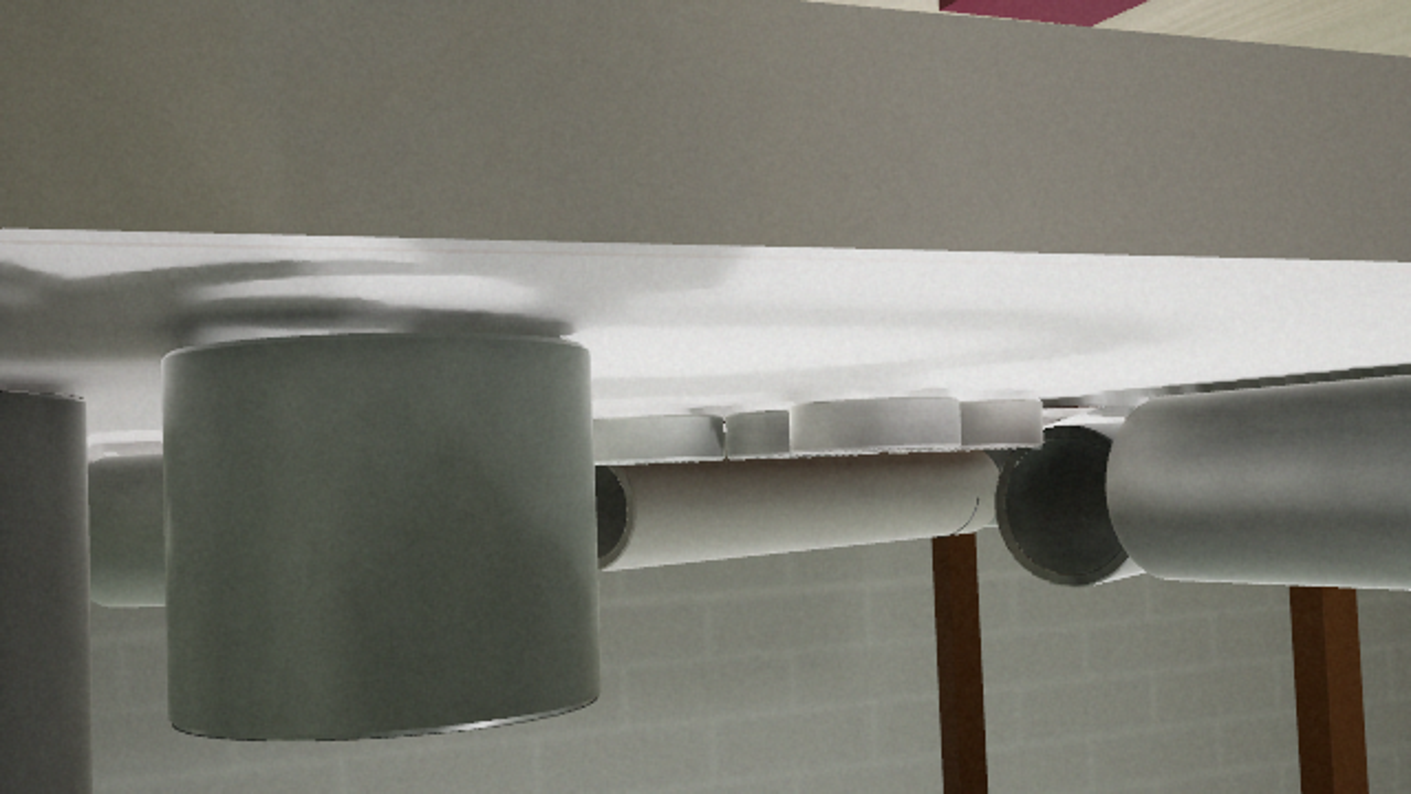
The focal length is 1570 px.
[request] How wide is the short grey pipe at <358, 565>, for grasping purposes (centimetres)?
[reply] 2.5 cm.
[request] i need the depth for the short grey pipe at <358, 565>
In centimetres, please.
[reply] 8.4 cm.
